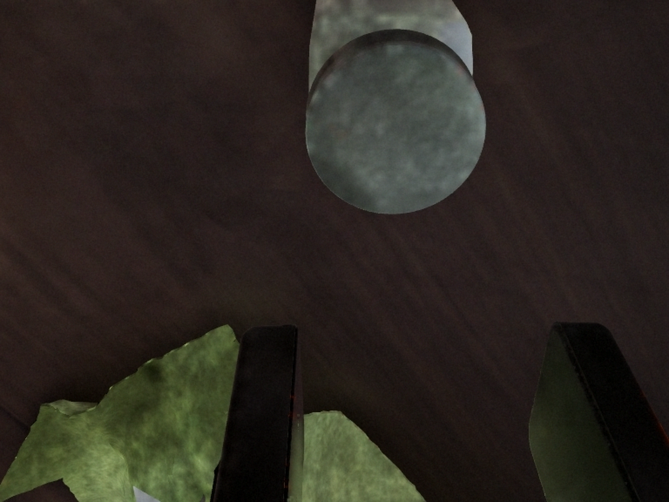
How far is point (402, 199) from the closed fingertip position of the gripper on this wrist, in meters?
0.082

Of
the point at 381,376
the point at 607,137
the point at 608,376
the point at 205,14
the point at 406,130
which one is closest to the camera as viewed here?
the point at 608,376

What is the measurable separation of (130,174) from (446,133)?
16.2 centimetres

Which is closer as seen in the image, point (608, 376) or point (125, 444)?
point (608, 376)

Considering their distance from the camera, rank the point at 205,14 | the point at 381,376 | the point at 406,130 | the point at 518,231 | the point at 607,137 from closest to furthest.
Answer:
the point at 406,130 → the point at 205,14 → the point at 607,137 → the point at 518,231 → the point at 381,376

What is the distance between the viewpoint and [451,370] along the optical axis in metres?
0.336

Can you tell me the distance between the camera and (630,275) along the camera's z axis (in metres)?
0.307

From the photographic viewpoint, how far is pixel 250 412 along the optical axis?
72 millimetres

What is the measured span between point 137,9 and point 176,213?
82 mm

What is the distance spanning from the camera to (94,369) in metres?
0.337

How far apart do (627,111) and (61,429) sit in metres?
0.294

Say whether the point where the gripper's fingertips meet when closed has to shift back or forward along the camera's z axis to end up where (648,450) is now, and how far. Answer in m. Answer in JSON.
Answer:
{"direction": "back", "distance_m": 0.026}

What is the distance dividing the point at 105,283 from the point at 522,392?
0.663ft

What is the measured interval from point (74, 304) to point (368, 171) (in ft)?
0.655

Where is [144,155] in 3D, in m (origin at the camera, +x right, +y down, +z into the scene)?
(-0.075, -0.038, 0.279)

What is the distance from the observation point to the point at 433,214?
29.2cm

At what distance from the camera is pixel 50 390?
1.128 ft

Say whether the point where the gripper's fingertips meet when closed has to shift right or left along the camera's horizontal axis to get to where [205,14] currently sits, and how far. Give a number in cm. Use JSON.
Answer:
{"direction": "left", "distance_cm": 5.7}

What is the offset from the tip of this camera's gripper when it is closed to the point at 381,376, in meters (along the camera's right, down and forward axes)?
(0.012, 0.043, 0.244)

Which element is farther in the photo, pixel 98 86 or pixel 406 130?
pixel 98 86

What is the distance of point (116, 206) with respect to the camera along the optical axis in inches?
11.44

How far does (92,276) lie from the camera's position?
0.309 meters

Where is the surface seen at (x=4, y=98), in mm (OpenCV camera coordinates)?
(-125, -57, 267)

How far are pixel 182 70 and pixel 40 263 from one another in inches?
4.36

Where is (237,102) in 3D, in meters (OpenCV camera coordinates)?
(-0.037, -0.056, 0.267)

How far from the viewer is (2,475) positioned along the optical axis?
1.233 ft

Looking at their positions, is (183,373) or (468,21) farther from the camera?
(183,373)
